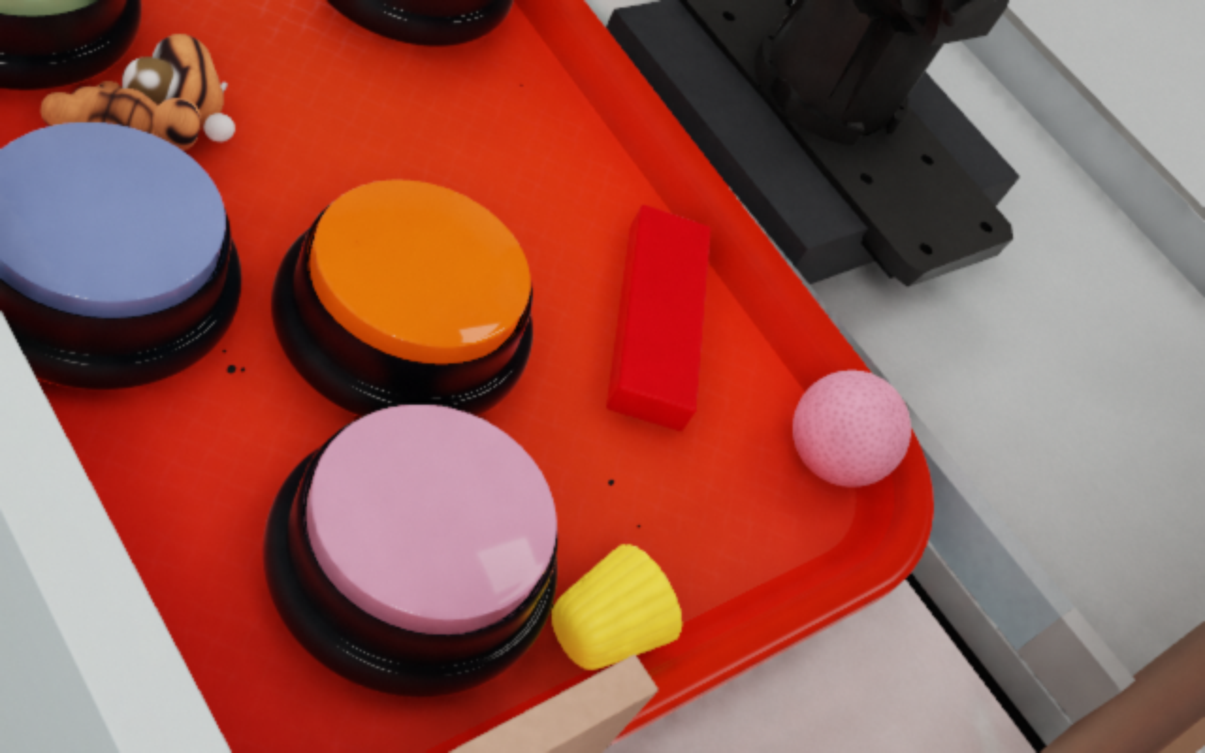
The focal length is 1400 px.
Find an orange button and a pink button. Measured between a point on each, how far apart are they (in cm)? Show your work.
Orange button: at (441, 285), depth ≈ 43.2 cm
Pink button: at (377, 584), depth ≈ 36.9 cm
Gap in the image plane ≈ 8.4 cm
Depth gap = 43.2 - 36.9 = 6.3 cm
Distance = √(gap in the image plane² + depth gap²) = √(8.4² + 6.3²) = 10.5 cm
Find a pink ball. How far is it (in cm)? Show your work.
Location: (831, 439)
Opposite edges: (793, 429), (910, 429)
Size in pixels = 910 - 793 = 117 px
True size ≈ 3.9 cm
Depth = focal length · true size / size in pixels = 1400 · 3.9 / 117 = 46.7 cm
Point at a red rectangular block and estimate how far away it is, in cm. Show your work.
Location: (654, 384)
Opposite edges: (617, 312), (704, 323)
Size in pixels = √((704 - 617)² + (323 - 312)²) = 88 px
True size ≈ 3.1 cm
Depth = focal length · true size / size in pixels = 1400 · 3.1 / 88 = 49.3 cm
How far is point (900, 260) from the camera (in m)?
0.56
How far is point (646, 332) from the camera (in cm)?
48.5
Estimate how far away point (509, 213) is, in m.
0.52
